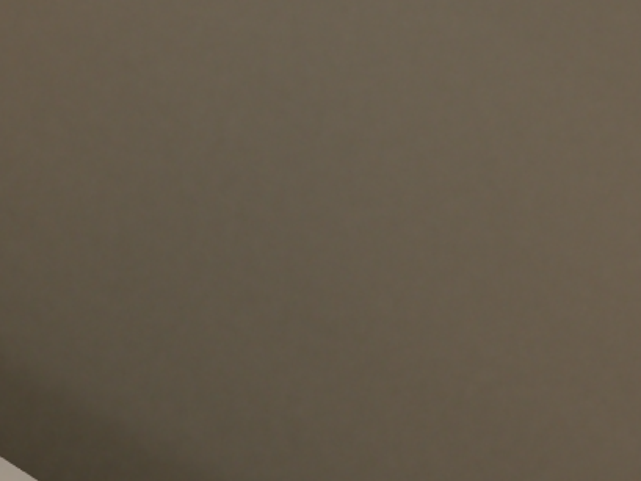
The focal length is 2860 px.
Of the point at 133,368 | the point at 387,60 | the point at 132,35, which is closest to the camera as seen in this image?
the point at 387,60

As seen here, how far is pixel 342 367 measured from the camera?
0.519 metres

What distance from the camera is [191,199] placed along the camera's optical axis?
0.535 meters

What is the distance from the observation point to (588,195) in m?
0.456

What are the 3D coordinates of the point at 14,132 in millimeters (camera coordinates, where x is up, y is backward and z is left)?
(22, -571, 61)

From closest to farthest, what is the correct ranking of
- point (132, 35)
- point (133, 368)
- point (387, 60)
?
1. point (387, 60)
2. point (132, 35)
3. point (133, 368)

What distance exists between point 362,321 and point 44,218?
0.092 m

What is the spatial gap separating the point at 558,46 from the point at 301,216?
8.0cm

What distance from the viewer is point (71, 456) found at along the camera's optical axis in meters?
0.598

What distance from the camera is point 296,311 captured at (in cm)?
52.3

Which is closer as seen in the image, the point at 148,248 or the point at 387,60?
the point at 387,60

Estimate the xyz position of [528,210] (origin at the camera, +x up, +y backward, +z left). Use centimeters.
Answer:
(0.5, -46.8, -3.4)

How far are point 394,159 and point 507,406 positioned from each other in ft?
0.152

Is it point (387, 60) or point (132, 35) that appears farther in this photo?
point (132, 35)

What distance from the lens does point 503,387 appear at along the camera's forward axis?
488 mm

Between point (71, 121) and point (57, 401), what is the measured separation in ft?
0.229

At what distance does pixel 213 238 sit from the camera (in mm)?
534

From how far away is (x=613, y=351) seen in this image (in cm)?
46.5

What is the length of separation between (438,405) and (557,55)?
8.0 cm

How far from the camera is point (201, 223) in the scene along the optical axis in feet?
1.757

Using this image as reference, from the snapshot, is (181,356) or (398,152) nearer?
(398,152)

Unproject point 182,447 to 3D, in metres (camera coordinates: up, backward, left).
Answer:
(-0.041, -0.566, 0.027)
